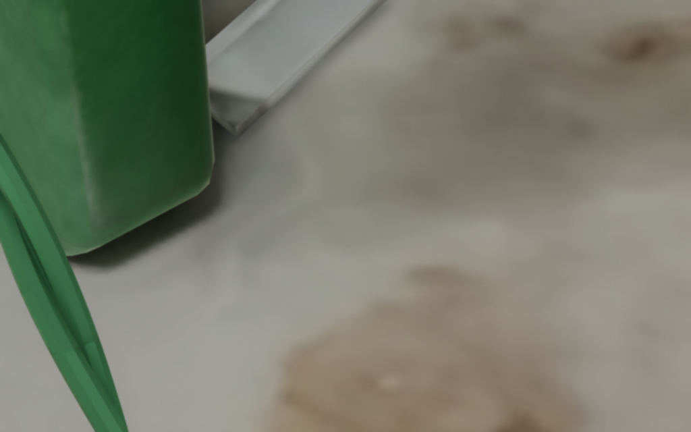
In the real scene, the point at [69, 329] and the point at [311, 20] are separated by 18 cm, point to point.
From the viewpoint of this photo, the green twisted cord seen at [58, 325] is 28 cm away.
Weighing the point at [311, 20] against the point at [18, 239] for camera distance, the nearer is the point at [18, 239].
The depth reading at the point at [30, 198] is 28 cm.
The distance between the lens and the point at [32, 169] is 38 cm.
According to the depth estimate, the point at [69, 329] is 28 cm from the camera.
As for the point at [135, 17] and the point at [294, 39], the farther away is the point at [294, 39].
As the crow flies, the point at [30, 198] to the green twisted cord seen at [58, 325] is 2 cm.
